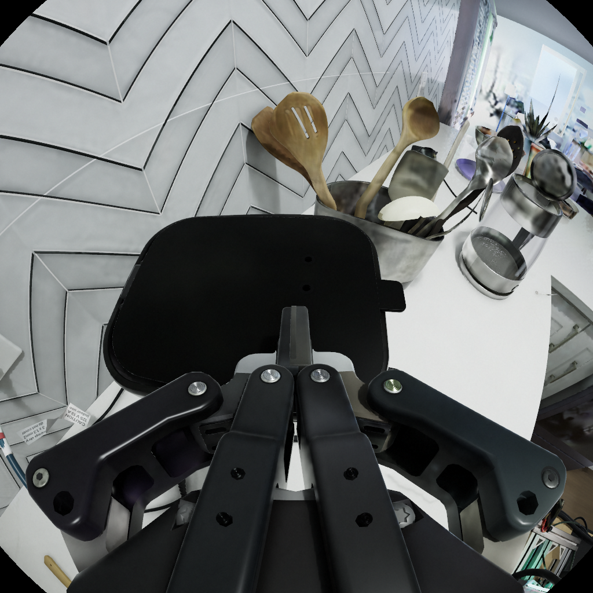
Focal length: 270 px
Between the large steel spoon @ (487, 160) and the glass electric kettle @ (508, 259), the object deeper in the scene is the glass electric kettle.
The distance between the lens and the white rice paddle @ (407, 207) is 32.2 cm.
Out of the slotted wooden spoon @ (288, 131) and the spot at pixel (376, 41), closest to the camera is the slotted wooden spoon @ (288, 131).
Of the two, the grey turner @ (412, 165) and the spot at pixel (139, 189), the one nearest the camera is the spot at pixel (139, 189).
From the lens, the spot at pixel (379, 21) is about 33.8 cm away.
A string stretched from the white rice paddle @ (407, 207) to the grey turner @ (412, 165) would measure 8.7 cm.
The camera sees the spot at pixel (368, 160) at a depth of 70.9 cm.
